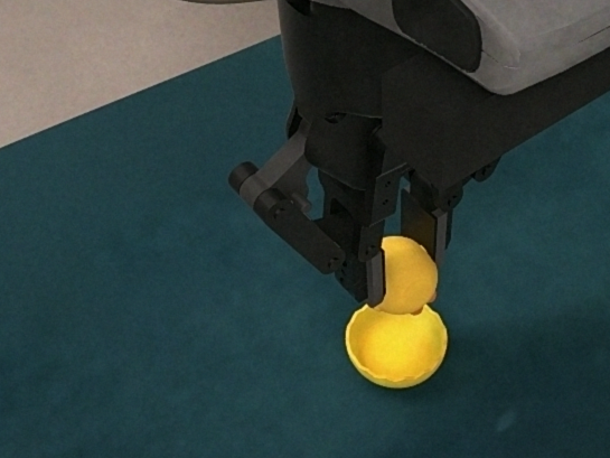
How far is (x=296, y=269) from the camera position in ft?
1.698

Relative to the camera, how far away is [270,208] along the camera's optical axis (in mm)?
330

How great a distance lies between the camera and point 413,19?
0.824 ft

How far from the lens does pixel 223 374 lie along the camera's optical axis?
47.8 cm

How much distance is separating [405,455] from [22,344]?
0.677ft

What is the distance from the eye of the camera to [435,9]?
0.796 ft

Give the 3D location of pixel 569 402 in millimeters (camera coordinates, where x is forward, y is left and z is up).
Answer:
(455, -122, -80)

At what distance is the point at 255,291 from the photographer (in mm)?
510

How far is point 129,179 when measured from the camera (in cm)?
57.1

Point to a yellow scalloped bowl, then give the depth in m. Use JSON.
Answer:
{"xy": [384, 353], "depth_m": 0.476}

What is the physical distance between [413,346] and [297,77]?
19.8 cm

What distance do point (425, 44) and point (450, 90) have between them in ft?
0.046

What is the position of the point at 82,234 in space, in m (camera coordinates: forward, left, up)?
(0.546, 0.128, -0.003)

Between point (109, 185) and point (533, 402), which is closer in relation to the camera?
point (533, 402)

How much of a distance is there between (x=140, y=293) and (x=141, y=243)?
3.6 centimetres

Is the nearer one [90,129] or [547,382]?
[547,382]

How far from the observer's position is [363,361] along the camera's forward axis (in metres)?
0.471

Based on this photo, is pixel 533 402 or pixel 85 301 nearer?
pixel 533 402
